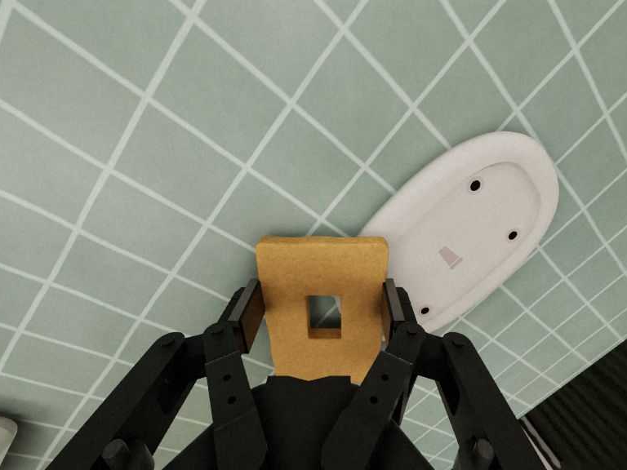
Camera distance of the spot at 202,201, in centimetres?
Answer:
Roughly 14.5 centimetres
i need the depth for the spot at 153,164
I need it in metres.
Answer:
Roughly 0.137 metres
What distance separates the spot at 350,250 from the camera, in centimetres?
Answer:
Roughly 14.0 centimetres
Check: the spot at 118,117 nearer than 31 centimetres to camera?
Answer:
Yes
